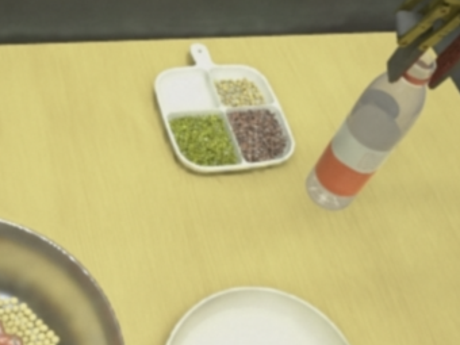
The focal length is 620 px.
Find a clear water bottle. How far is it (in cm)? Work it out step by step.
Location: (348, 152)
Endpoints: (349, 111), (396, 147)
Size in the image = √((396 − 349)² + (147 − 111)²) = 59 px
Physical size ≈ 6.0 cm
Depth = focal length × physical size ÷ size in the image = 620 × 6.0 ÷ 59 = 63.1 cm
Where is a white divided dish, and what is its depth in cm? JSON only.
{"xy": [183, 83], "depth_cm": 82.2}
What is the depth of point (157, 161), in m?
0.750
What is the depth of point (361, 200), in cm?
79.2
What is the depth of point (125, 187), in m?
0.720
